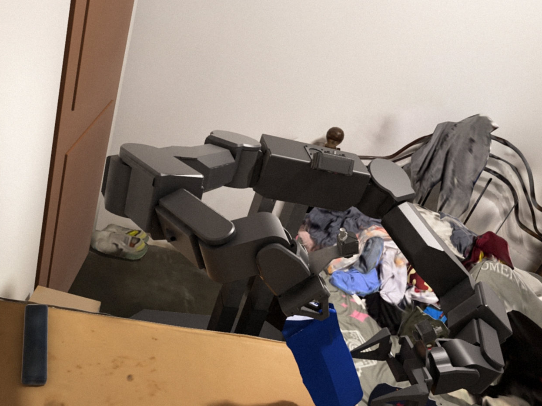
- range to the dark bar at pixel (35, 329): 0.87 m.
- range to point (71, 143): 1.59 m.
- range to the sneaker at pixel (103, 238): 2.45 m.
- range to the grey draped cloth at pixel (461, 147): 2.27 m.
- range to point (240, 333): 1.64 m.
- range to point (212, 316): 1.63 m.
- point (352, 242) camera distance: 0.71 m.
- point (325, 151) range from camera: 1.14 m.
